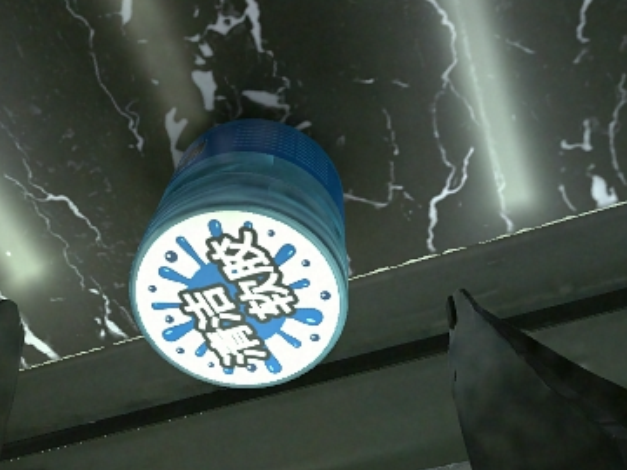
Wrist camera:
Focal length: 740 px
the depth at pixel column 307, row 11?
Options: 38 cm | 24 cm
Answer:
24 cm
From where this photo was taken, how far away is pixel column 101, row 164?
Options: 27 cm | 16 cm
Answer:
27 cm
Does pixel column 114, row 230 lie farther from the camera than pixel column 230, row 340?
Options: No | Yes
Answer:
Yes
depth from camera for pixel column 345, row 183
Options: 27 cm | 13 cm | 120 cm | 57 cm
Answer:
27 cm
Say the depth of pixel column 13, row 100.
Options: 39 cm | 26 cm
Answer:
26 cm
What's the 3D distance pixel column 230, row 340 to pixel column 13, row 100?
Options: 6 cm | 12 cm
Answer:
12 cm
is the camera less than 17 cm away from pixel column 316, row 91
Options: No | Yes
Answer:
No
